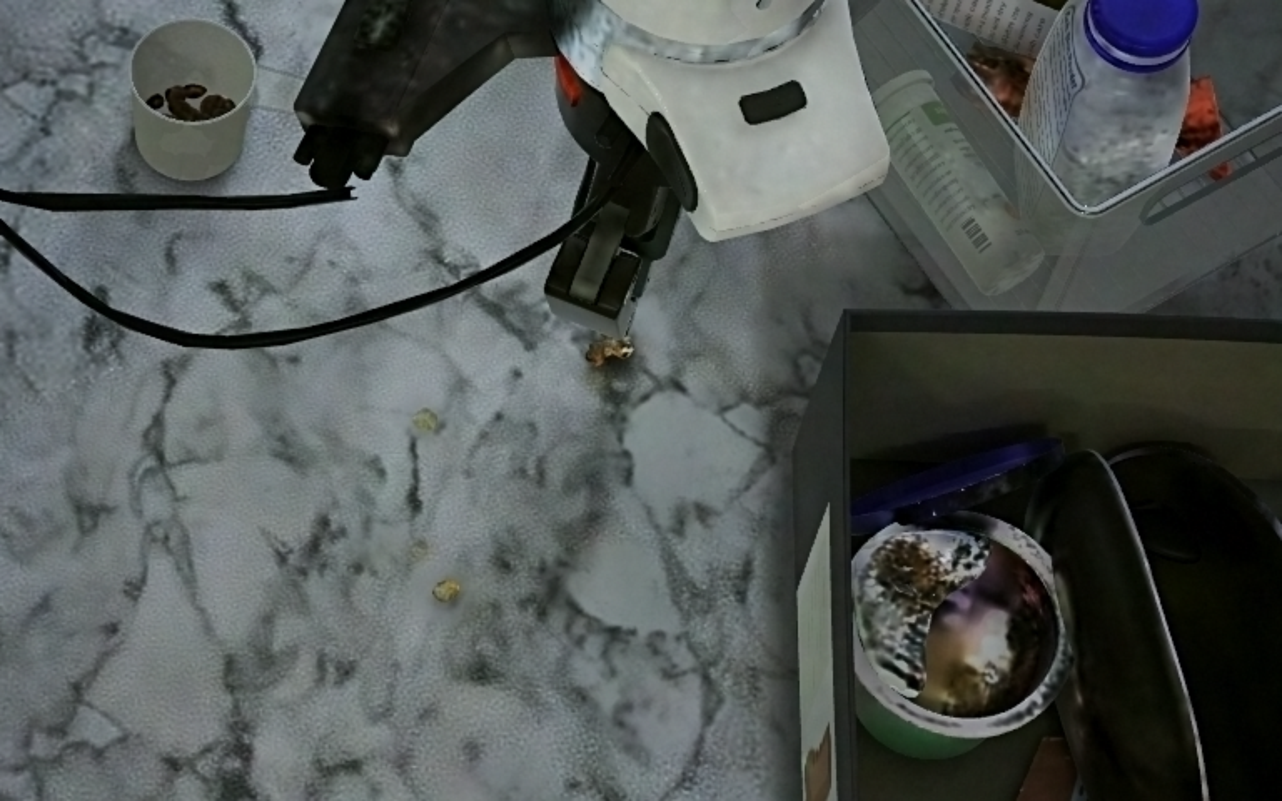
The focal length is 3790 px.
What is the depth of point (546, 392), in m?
1.419
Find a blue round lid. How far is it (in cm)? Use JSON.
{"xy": [990, 478], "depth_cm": 132.4}
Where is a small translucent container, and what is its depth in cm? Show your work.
Location: (184, 122)
Endpoints: (158, 171), (241, 40)
Size in pixels = √((241 − 158)² + (171 − 40)²) = 155 px
True size ≈ 6.1 cm
Distance = focal length × true size ÷ size in pixels = 3790 × 6.1 ÷ 155 = 149.2 cm
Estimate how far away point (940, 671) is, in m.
1.332
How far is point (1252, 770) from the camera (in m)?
1.369
